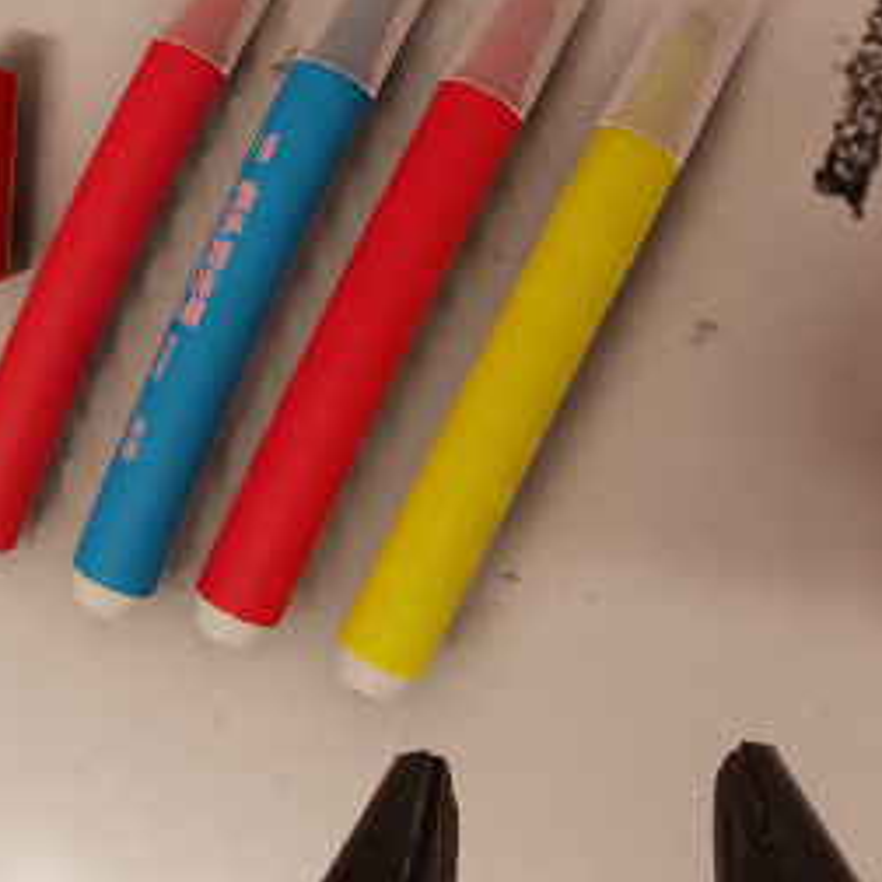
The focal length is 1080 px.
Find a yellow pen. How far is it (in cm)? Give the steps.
Position in the image: (505, 390)
Edge pixels: (360, 692), (641, 137)
Apparent span = sqrt((641 - 360)**2 + (692 - 137)**2) = 622 px
Actual span ~ 9.7 cm
Distance = focal length * actual span / apparent span = 1080 * 9.7 / 622 = 16.8 cm
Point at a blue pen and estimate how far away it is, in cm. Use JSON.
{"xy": [194, 351], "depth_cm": 16.3}
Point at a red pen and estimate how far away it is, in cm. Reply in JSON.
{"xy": [1, 477], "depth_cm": 16.5}
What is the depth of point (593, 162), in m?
0.165
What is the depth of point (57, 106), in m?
0.181
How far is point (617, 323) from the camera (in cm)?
17.8
